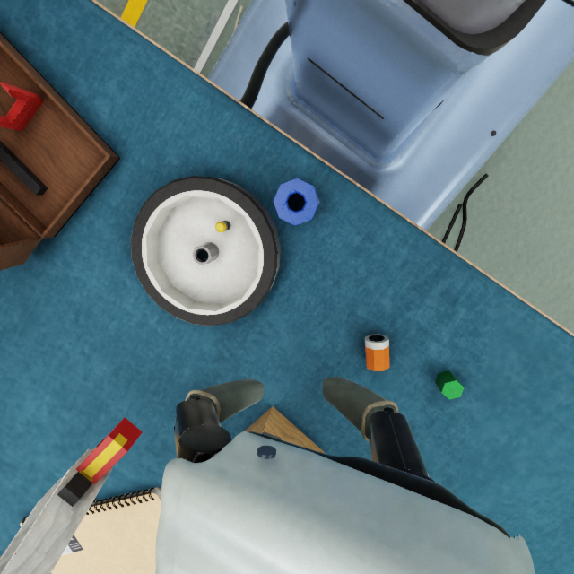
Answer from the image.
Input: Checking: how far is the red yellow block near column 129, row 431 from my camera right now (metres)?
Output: 0.228 m.
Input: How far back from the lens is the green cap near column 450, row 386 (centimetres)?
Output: 33.4 cm.
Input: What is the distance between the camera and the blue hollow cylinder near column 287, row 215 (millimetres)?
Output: 283 mm.
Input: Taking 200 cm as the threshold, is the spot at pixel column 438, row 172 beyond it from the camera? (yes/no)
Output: No.
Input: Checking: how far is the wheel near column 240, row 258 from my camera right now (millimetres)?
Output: 340 mm.
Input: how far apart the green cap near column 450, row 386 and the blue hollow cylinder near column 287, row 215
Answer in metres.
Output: 0.227 m.
